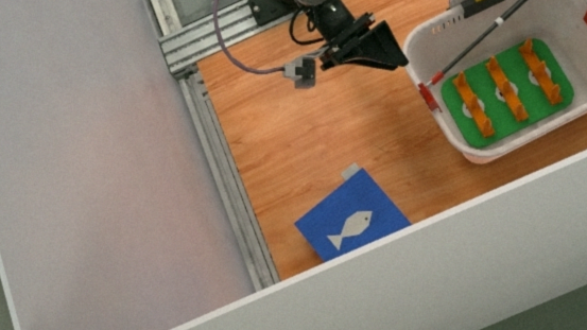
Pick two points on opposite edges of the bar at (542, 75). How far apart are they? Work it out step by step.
True span ≈ 13.1 cm
Edges: (524, 44), (559, 102)
Apparent span = √((559 - 524)² + (102 - 44)²) = 68 px
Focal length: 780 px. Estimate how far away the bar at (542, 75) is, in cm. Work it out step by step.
Depth = focal length × true span / apparent span = 780 × 13.1 / 68 = 150.3 cm
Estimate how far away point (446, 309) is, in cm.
104.3
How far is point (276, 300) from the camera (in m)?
0.608
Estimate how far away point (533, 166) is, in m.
1.504
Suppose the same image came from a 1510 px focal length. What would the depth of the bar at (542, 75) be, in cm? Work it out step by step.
Depth = focal length × true span / apparent span = 1510 × 13.1 / 68 = 290.9 cm
